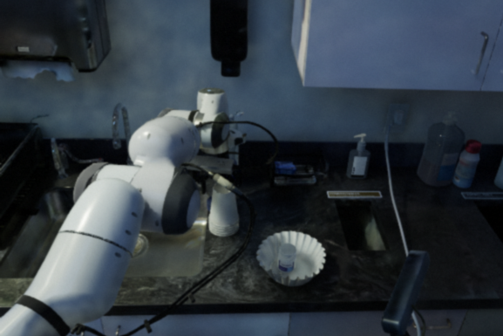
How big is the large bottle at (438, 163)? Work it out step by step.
Physical size ≈ 22.0 cm
Opposite edges: (433, 185), (448, 125)
Size in the image = √((448 − 433)² + (185 − 125)²) = 62 px
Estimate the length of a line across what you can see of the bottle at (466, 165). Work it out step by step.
Physical size ≈ 17.7 cm
Opposite edges: (460, 187), (475, 139)
Size in the image = √((475 − 460)² + (187 − 139)²) = 50 px
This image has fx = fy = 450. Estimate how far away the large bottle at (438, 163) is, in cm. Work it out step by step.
Distance from the camera = focal length × physical size ÷ size in the image = 450 × 22.0 ÷ 62 = 159.7 cm
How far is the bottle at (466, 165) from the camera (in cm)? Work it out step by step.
Distance from the camera = focal length × physical size ÷ size in the image = 450 × 17.7 ÷ 50 = 159.3 cm
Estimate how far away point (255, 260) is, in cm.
122.1
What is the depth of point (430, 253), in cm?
128.2
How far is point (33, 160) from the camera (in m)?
1.403
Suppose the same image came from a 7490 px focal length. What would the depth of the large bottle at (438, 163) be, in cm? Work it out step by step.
Distance from the camera = focal length × physical size ÷ size in the image = 7490 × 22.0 ÷ 62 = 2657.7 cm
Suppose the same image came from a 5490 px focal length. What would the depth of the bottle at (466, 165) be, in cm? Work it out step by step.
Distance from the camera = focal length × physical size ÷ size in the image = 5490 × 17.7 ÷ 50 = 1943.5 cm
